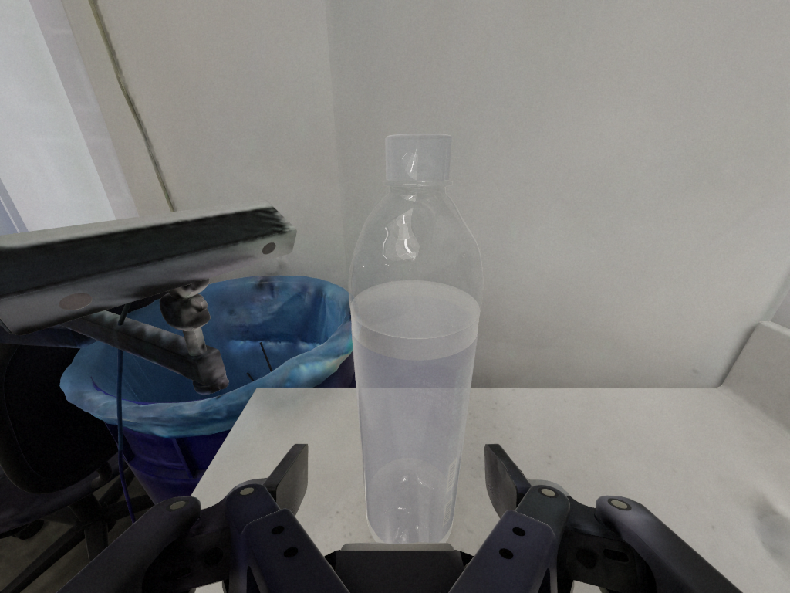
**Q: lateral offset of the spot at pixel x=662, y=507 from the end effector's fingertips.
A. left by 23.2 cm
B. right by 23.2 cm**
B

**The spot at pixel x=662, y=507 — how far ahead of the fingertips along the approach axis?
A. 7.8 cm
B. 11.2 cm**
B

**wrist cam says up or down from the gripper's centerline for the spot at pixel x=152, y=347?
A. down
B. up**
B

**Where's the spot at pixel x=152, y=347 relative to the claw, left or right?
A. right
B. left**
B

**Up or down in the image to point at the spot at pixel x=662, y=507?
A. up
B. down**
B

**Does the spot at pixel x=346, y=354 lie left or right of the jaws?
A. right
B. left**
B

**what's the forward distance to the spot at pixel x=346, y=354 from the fingertips along the gripper's pointing direction
A. 42.3 cm
B. 26.0 cm**
A

